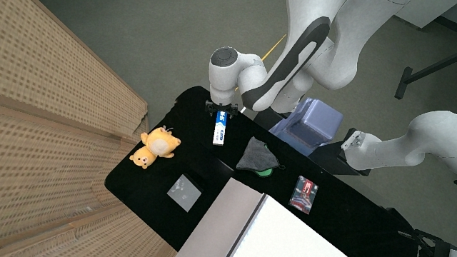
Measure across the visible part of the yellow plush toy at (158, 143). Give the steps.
True span ≈ 21.2 cm
Edges: (130, 156), (174, 137)
Span in the image = √((174 - 130)² + (156 - 137)²) = 48 px
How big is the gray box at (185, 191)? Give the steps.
True span ≈ 11.5 cm
Edges: (175, 182), (196, 201)
Span in the image = √((196 - 175)² + (201 - 182)²) = 28 px
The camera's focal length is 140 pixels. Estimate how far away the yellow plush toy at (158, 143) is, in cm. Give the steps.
Distance from the camera = focal length · true span / span in the image = 140 · 21.2 / 48 = 61.8 cm
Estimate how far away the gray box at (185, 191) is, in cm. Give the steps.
Distance from the camera = focal length · true span / span in the image = 140 · 11.5 / 28 = 57.5 cm
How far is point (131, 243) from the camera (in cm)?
87.1
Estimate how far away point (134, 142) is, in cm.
114.7
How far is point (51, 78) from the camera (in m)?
0.61
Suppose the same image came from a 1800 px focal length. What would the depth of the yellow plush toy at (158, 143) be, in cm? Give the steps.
Distance from the camera = focal length · true span / span in the image = 1800 · 21.2 / 48 = 795.0 cm
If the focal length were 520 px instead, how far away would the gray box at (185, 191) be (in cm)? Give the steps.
Distance from the camera = focal length · true span / span in the image = 520 · 11.5 / 28 = 213.6 cm
